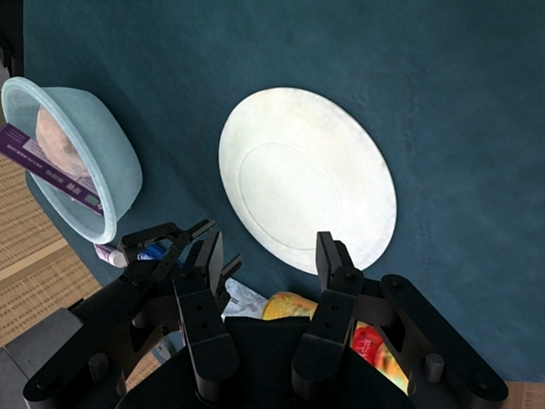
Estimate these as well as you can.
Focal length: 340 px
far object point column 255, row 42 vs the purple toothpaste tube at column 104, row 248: the purple toothpaste tube at column 104, row 248
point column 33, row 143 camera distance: 50.3 centimeters
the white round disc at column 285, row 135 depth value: 29.7 centimeters
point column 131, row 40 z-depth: 38.9 centimeters
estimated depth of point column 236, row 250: 46.5 centimeters
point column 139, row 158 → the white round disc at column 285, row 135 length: 29.8 centimeters
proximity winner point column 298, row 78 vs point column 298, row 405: point column 298, row 405
